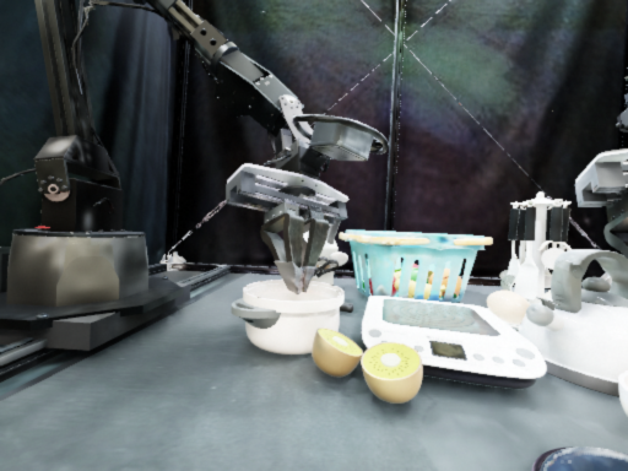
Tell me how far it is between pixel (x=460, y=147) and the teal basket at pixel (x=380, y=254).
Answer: around 48.5 centimetres
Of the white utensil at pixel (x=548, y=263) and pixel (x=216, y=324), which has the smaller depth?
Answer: pixel (x=216, y=324)
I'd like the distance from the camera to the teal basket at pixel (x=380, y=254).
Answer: around 47.5 centimetres
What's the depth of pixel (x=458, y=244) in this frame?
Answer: around 47.7 centimetres
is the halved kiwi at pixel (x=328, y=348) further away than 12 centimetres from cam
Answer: yes
